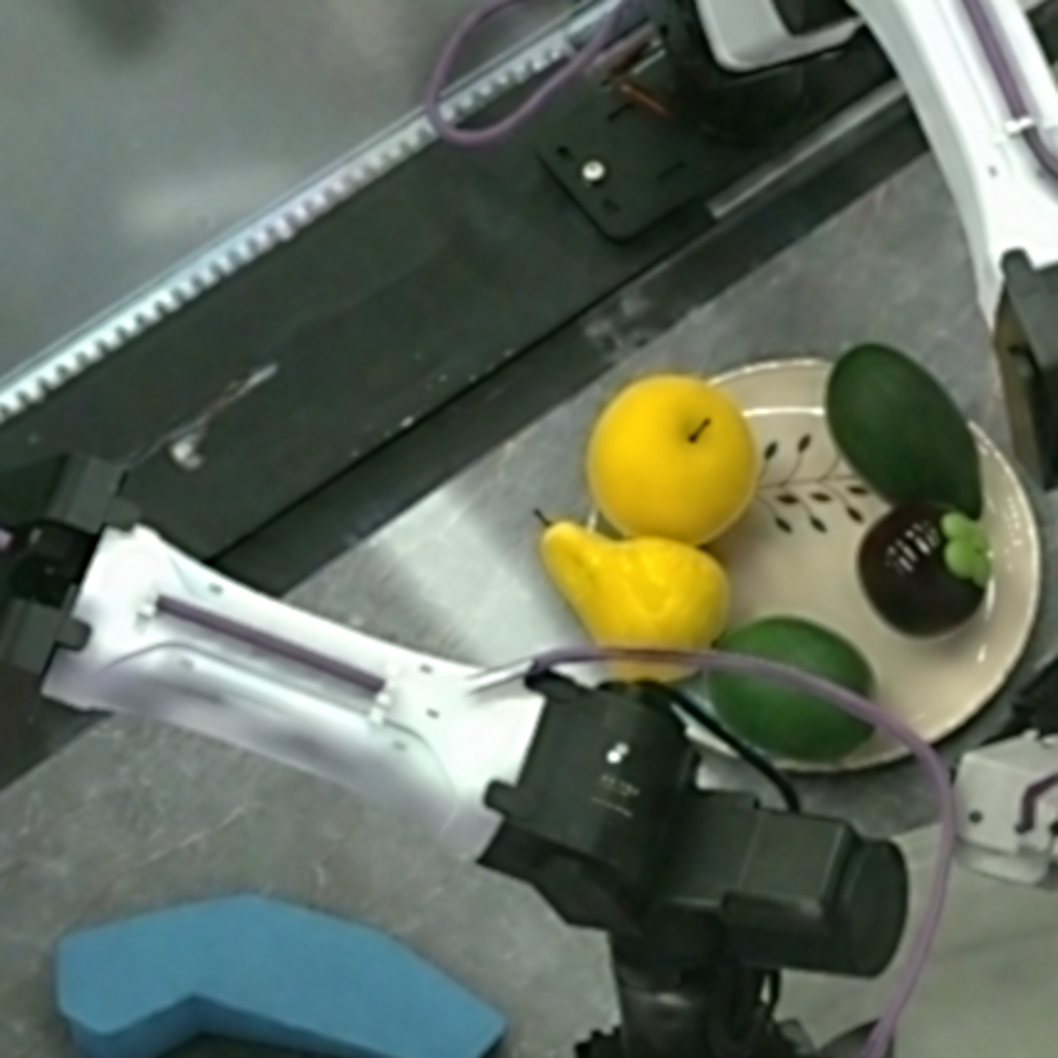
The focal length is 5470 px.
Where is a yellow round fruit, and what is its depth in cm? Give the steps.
Location: (690, 464)
Opposite edges: (590, 447), (758, 472)
Span in pixels = √((758 - 590)² + (472 - 447)²) = 170 px
Real span ≈ 7.7 cm
Distance = focal length · real span / span in pixels = 5470 · 7.7 / 170 = 247.8 cm
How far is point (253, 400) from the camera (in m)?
2.554
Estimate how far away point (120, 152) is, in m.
2.599
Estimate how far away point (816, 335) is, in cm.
260.3
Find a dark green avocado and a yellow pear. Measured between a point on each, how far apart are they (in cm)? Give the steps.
Dark green avocado: pixel (937, 447), depth ≈ 252.1 cm
Yellow pear: pixel (600, 573), depth ≈ 247.8 cm
Gap across the image ≈ 16.1 cm
Depth gap = 252.1 - 247.8 = 4.3 cm
Total distance = √(gap across the image² + depth gap²) = √(16.1² + 4.3²) = 16.7 cm
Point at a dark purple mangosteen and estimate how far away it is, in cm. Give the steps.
Location: (942, 561)
Opposite edges: (877, 520), (973, 616)
Span in pixels = √((973 - 877)² + (616 - 520)²) = 136 px
Real span ≈ 6.2 cm
Distance = focal length · real span / span in pixels = 5470 · 6.2 / 136 = 249.4 cm
